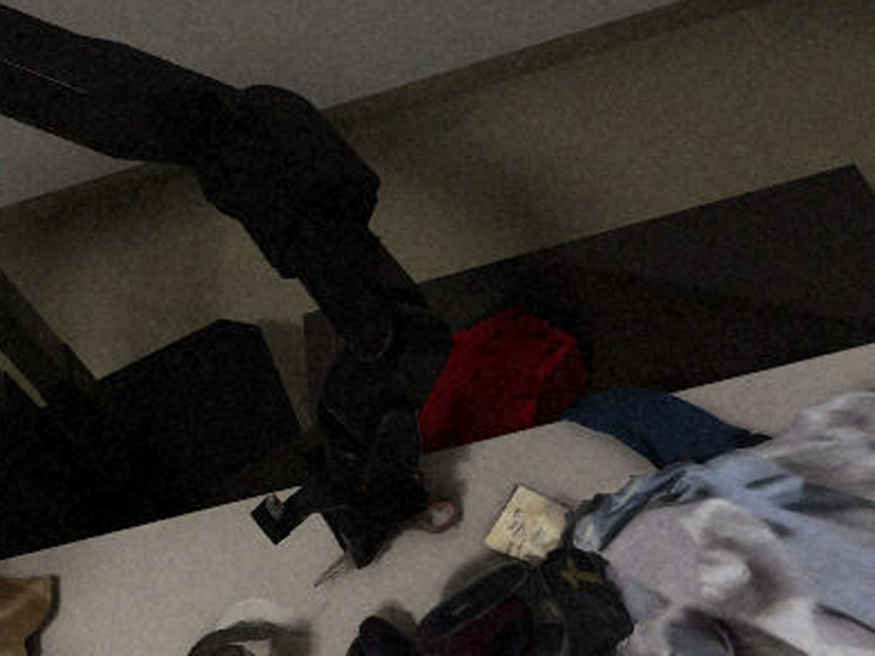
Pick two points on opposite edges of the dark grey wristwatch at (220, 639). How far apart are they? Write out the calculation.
Real size ≈ 6.9 cm
Opposite edges: (191, 647), (267, 628)
Size in the image = √((267 - 191)² + (647 - 628)²) = 78 px
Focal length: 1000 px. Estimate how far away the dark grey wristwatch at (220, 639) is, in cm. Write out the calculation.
Depth = focal length · real size / size in the image = 1000 · 6.9 / 78 = 88.5 cm
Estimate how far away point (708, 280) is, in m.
1.45
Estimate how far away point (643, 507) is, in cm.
73.8
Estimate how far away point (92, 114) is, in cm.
91.8
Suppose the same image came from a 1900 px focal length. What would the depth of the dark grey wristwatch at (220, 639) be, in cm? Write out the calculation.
Depth = focal length · real size / size in the image = 1900 · 6.9 / 78 = 168.1 cm
